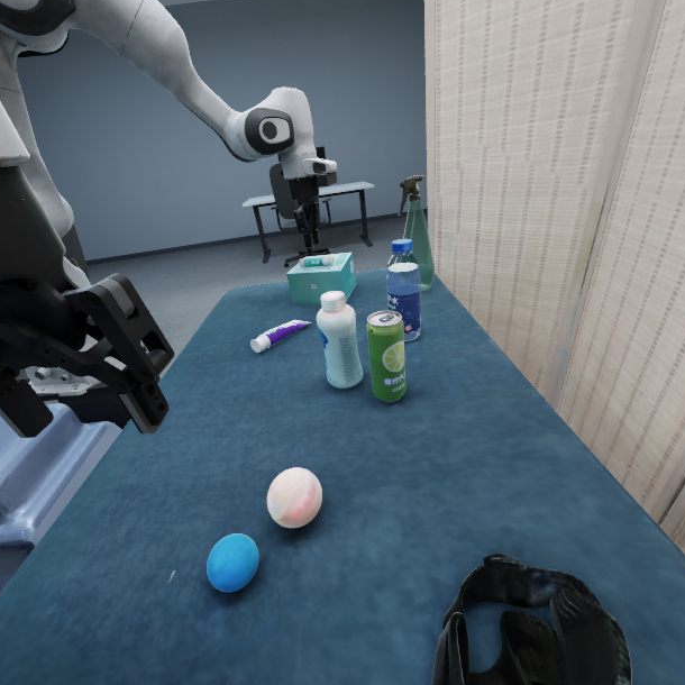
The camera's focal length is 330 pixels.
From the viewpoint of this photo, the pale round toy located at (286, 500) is 36 cm away.
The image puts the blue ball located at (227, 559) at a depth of 32 cm.
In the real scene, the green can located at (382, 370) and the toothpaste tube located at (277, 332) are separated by 34 cm, point to point.
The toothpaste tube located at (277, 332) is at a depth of 78 cm.
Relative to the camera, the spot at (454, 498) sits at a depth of 39 cm.
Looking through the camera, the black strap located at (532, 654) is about 25 cm away.
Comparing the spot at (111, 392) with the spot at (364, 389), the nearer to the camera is the spot at (364, 389).
